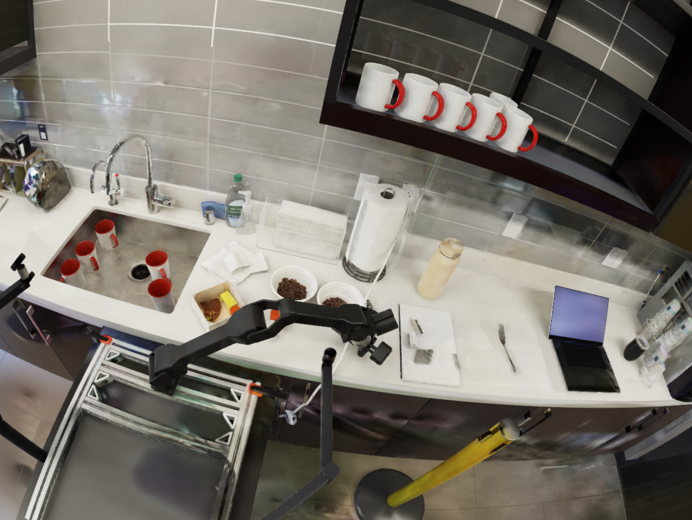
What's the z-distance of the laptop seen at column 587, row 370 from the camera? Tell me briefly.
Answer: The camera is 4.0 feet from the laptop seen at column 587, row 370.
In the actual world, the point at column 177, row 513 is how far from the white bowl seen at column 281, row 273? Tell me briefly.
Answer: Best guess: 2.6 feet.
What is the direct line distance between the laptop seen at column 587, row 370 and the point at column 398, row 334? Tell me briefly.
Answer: Around 2.7 feet, point to point.
